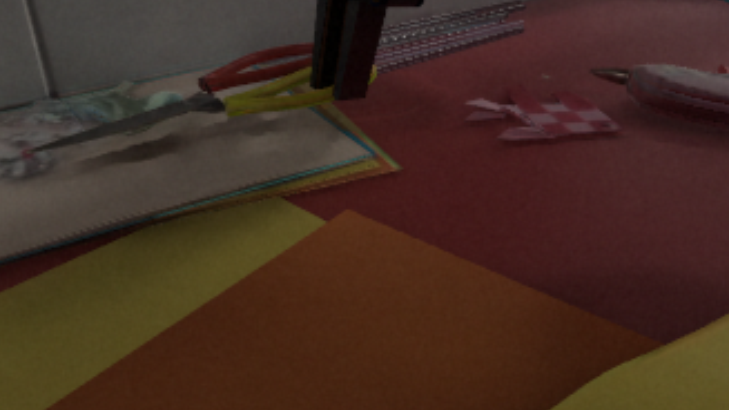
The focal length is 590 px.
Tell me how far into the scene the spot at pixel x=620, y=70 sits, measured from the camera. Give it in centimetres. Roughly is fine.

41 centimeters.

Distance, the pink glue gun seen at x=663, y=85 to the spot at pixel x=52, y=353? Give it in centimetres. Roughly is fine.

36 centimeters.

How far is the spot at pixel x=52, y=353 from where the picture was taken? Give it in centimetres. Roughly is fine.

21 centimeters.

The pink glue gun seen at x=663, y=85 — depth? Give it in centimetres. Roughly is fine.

38 centimeters.

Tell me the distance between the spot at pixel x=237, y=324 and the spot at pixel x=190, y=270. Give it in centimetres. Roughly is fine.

4 centimeters.

